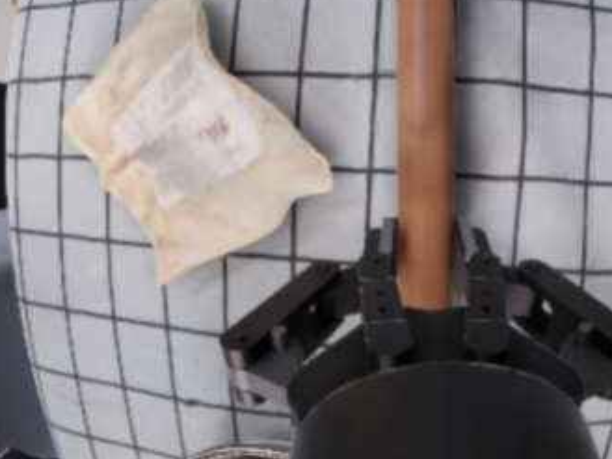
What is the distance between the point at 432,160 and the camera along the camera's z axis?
194 millimetres

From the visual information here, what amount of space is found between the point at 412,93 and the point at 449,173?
0.125 feet

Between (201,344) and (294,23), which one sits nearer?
(294,23)

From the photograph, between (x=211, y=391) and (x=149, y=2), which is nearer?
(x=149, y=2)

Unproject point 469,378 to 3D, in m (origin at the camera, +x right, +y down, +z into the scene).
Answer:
(0.030, 0.029, 0.085)

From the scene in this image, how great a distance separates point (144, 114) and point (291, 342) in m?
0.14

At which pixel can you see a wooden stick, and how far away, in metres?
(419,56), 0.188 metres

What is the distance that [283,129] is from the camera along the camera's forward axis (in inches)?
8.33

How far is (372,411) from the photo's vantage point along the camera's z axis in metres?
0.09

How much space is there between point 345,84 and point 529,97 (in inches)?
3.64

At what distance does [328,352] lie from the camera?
0.450ft

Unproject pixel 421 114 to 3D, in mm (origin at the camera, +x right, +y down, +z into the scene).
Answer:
(48, -48, 192)

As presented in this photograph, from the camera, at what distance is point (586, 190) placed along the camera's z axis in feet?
0.70

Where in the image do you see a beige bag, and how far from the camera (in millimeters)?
[173,104], 219 millimeters

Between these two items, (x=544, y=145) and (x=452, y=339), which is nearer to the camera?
(x=452, y=339)

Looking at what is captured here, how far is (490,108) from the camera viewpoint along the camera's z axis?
0.707 ft

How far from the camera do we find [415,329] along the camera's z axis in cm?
14.1

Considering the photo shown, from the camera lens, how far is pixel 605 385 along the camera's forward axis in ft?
0.40

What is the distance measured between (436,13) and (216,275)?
173mm
